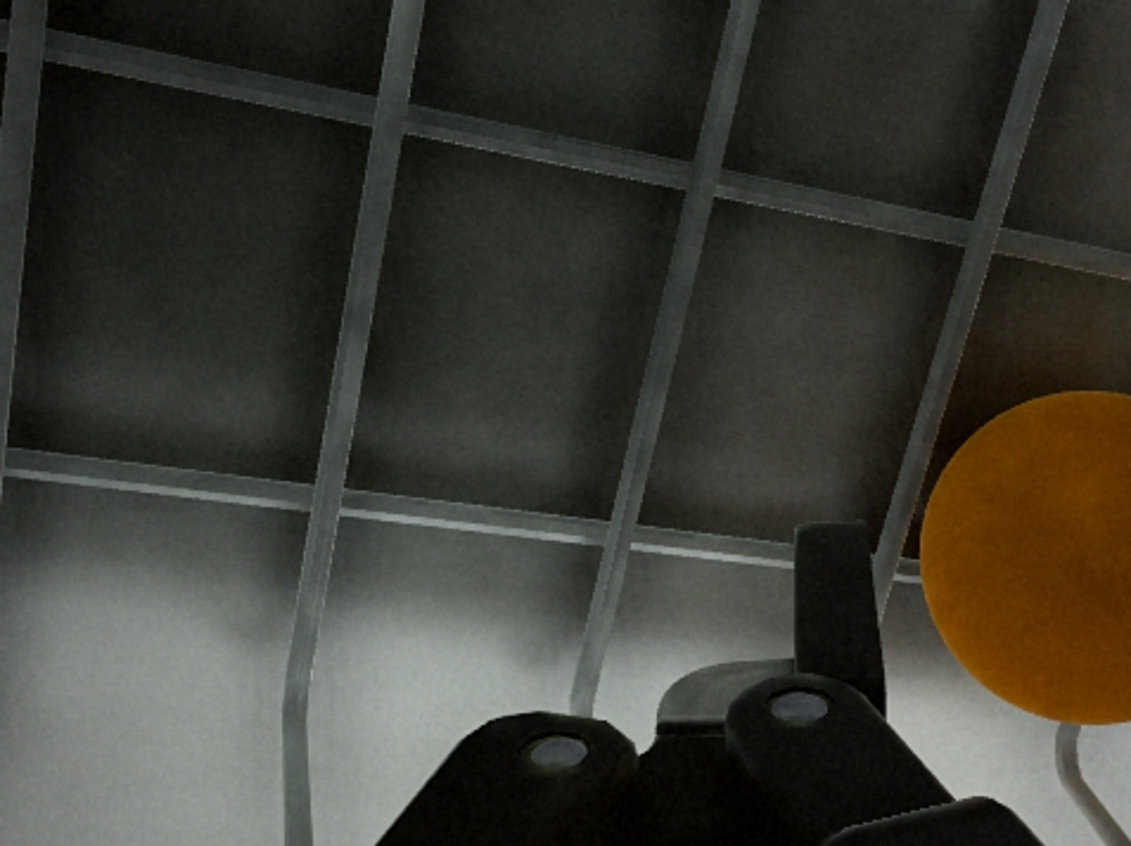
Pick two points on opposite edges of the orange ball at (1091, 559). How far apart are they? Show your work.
Physical span: about 3.8 cm
Edges: (1091, 391), (1091, 724)
Apparent span = 724 - 391 = 333 px
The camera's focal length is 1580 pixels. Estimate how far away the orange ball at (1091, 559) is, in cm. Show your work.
Distance from the camera = focal length * physical span / apparent span = 1580 * 3.8 / 333 = 18.0 cm
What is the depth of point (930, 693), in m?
0.218
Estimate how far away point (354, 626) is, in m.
0.191
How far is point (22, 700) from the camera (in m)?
0.183
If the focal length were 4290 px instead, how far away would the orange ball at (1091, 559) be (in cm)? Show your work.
Distance from the camera = focal length * physical span / apparent span = 4290 * 3.8 / 333 = 49.0 cm
